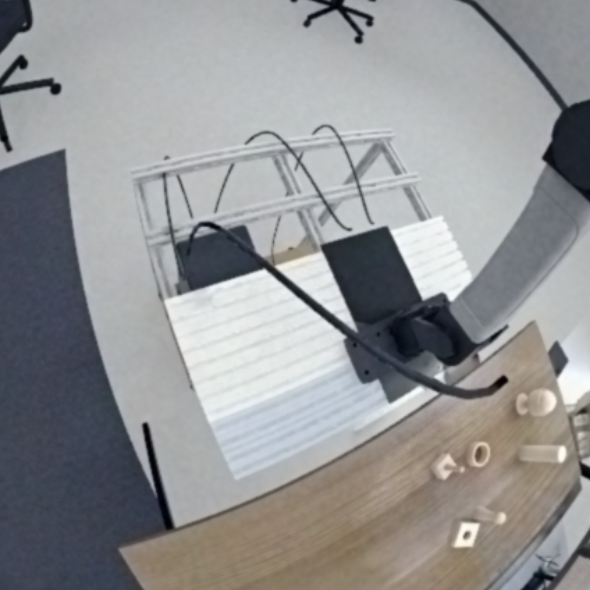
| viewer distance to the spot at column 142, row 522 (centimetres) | 87.5 |
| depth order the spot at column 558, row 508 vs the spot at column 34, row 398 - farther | spot at column 34, row 398 |
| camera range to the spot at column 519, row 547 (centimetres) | 44.6 |
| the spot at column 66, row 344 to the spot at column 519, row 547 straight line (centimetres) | 130.6 |
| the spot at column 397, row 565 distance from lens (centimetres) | 39.0 |
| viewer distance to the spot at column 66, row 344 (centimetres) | 96.1 |
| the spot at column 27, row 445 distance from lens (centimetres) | 82.5 |
